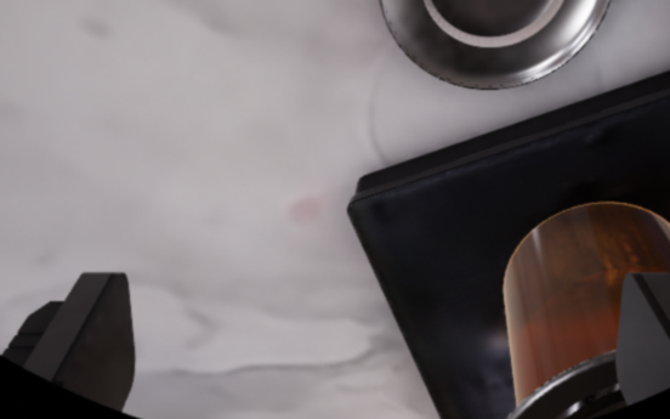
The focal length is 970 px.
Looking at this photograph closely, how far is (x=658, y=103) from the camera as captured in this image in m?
0.295

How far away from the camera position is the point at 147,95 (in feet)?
1.067

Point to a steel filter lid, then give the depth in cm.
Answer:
(484, 1), 30.4 cm

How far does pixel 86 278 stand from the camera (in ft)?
0.534

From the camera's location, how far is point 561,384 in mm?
227

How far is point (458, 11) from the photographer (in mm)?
306

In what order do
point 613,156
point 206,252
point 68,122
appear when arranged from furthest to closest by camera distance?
point 206,252 → point 68,122 → point 613,156

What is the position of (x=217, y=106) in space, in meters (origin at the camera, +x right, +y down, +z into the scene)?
(-0.039, -0.035, 0.327)

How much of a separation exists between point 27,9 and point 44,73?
0.072 ft

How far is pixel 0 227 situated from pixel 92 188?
0.039 meters

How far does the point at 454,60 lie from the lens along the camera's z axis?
30.8 centimetres

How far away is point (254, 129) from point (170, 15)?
0.047 meters

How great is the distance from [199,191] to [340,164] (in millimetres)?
51

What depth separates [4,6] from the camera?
12.27 inches

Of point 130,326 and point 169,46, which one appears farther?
point 169,46

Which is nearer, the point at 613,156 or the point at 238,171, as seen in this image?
the point at 613,156

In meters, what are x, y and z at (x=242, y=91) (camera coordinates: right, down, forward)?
(-0.031, -0.039, 0.324)

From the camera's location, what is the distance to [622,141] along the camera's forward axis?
0.991 ft
